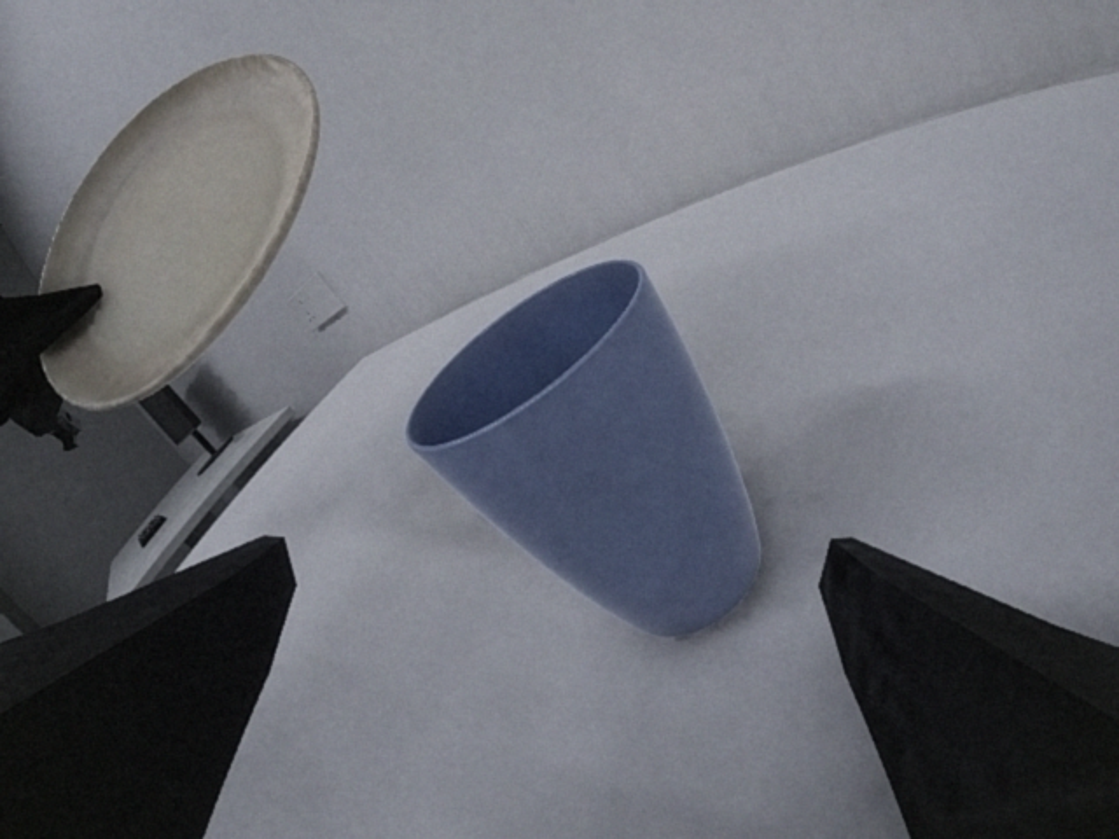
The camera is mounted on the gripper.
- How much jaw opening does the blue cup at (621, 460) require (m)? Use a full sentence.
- Width-wise, the blue cup at (621, 460) comes in at 0.065 m.
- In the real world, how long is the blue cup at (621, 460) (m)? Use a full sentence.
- At full length, the blue cup at (621, 460) measures close to 0.119 m.
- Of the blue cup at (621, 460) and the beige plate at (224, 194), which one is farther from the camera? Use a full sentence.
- Of the pair the beige plate at (224, 194) and the blue cup at (621, 460), the one farther out is the beige plate.
